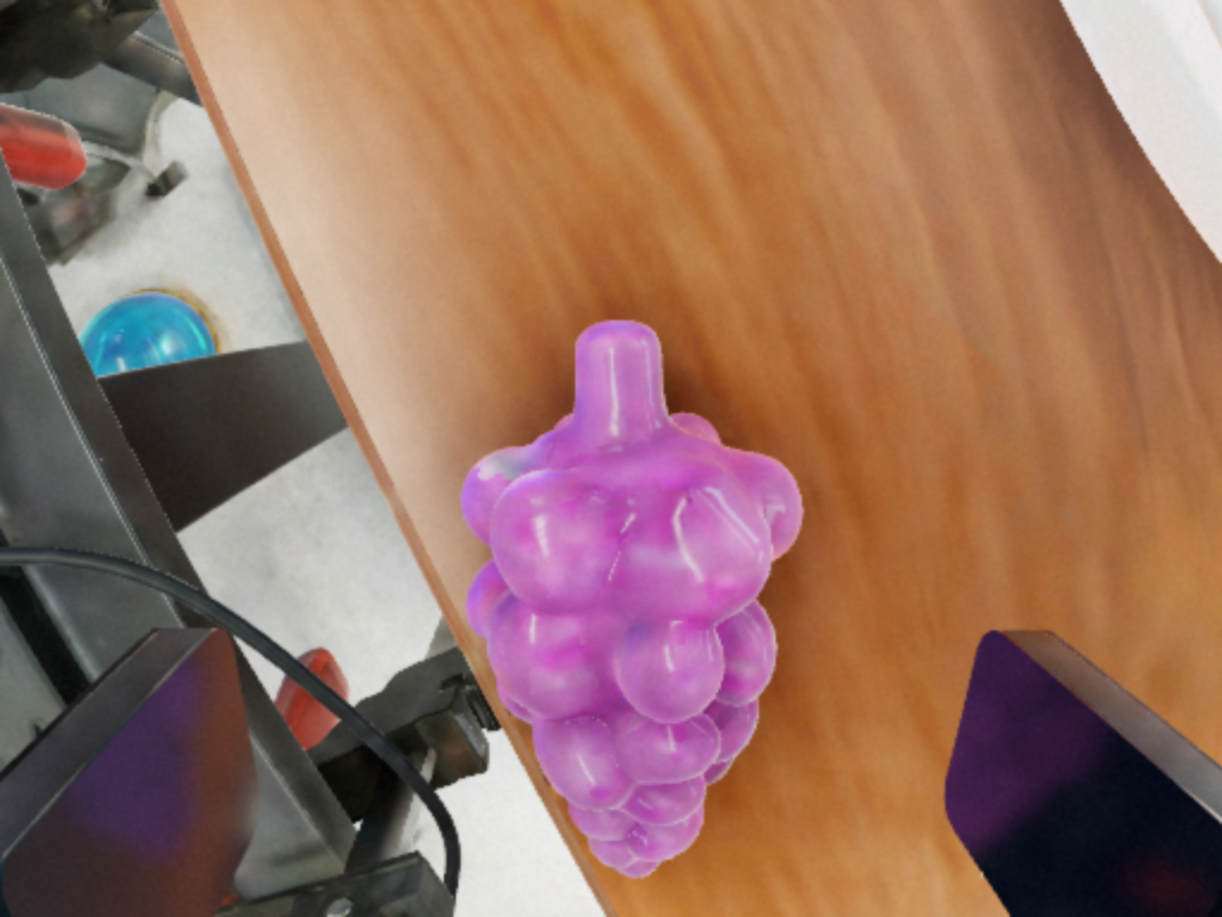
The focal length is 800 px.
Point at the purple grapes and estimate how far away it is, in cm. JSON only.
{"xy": [626, 531], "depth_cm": 8.0}
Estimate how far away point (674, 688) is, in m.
0.08
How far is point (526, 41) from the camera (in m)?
0.10
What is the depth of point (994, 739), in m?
0.07
